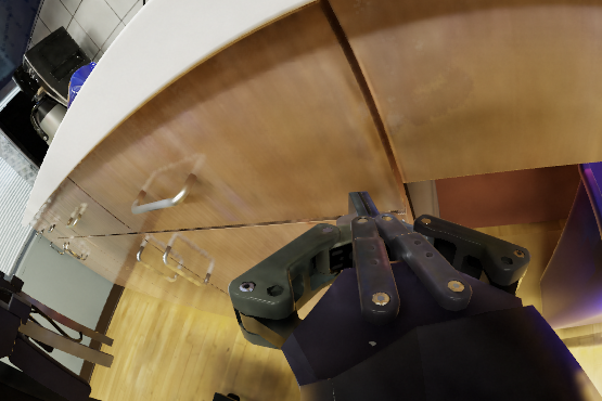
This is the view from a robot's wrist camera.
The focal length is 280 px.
How far left or right should I steer the arm to line up with the point at <240, 208>? Measure in centimeters. Answer: 9.4 cm left
How far left or right should I steer the arm to line up with the point at <244, 145>? Measure in centimeters. Answer: 7.6 cm left
How far left or right should I steer the arm to line up with the point at <294, 232>? Measure in centimeters. Answer: 4.2 cm left
remaining TCP advance to the point at <240, 208>? Measure in centimeters. Answer: approximately 7.9 cm
How far ahead, along the approach direction, is the point at <244, 145> from the gripper fingers? Measure in centimeters. Answer: approximately 3.0 cm
Depth of the point at <294, 232> from the viewer? Measure in centimeters. Answer: approximately 27.4 cm
